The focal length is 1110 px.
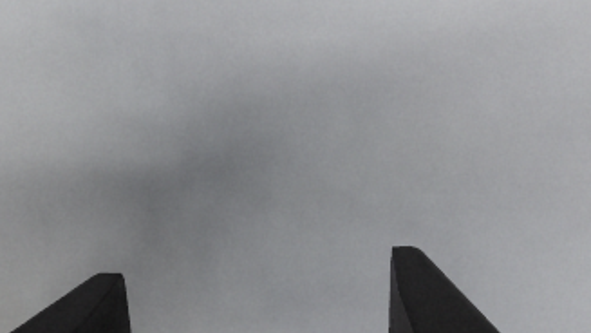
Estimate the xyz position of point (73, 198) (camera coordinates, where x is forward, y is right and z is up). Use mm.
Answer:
(190, -37, -5)

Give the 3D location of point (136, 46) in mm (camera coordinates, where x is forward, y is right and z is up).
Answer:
(167, -24, 18)

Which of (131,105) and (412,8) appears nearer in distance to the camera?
(412,8)

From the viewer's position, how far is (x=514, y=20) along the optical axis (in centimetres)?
14.4

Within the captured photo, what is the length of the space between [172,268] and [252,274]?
14mm

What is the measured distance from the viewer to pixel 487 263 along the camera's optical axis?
18.2 centimetres

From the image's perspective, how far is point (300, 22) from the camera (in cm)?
15.3

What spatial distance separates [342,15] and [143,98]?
0.129 ft

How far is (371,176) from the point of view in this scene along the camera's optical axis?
0.564ft

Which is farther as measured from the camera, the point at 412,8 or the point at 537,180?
the point at 537,180

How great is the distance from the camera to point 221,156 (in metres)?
0.177

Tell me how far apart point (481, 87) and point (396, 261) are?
1.98 inches

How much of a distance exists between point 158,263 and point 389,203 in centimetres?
4.4

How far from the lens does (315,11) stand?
0.151 m

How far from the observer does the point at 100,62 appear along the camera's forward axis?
17.2 centimetres

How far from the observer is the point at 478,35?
0.147 metres

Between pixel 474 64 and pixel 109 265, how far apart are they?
0.079m

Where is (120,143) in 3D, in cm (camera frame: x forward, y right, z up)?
(18.1, -2.8, 0.4)

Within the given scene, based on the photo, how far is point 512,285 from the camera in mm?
184

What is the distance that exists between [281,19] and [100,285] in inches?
2.13
